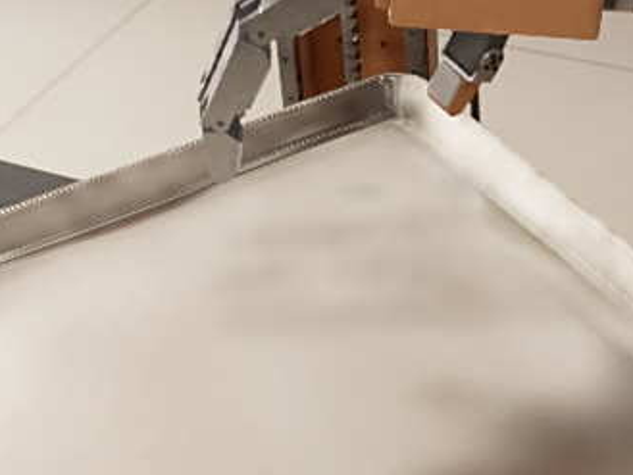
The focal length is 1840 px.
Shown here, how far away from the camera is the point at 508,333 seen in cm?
114.4

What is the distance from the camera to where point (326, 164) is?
4.308 feet

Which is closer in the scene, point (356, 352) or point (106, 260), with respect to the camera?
point (356, 352)

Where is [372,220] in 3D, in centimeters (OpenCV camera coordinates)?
(3.8, -1.2, 125.4)

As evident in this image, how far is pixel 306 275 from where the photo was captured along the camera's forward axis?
120.9cm

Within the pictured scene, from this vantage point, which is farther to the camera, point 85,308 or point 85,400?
point 85,308

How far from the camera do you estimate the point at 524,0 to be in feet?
3.442

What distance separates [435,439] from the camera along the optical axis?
107.2 centimetres

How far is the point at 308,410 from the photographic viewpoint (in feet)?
3.613

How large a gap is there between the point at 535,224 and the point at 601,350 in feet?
0.445

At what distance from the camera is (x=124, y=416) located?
1111mm

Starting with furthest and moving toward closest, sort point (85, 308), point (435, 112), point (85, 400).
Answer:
point (435, 112) > point (85, 308) > point (85, 400)

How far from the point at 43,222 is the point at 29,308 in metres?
0.080

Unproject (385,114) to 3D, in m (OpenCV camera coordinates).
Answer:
(0.051, -0.091, 1.356)

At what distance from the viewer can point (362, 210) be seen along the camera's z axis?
4.146 ft

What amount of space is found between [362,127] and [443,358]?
27.1 centimetres

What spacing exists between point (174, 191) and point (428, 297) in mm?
218

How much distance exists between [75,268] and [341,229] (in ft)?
0.588

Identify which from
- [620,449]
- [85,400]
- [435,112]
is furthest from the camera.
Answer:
[435,112]

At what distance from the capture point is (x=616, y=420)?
1.072 m

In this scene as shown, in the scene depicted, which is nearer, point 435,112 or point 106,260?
point 106,260

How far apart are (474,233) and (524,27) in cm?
21.1

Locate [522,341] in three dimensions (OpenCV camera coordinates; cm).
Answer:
(12.8, 6.5, 113.7)
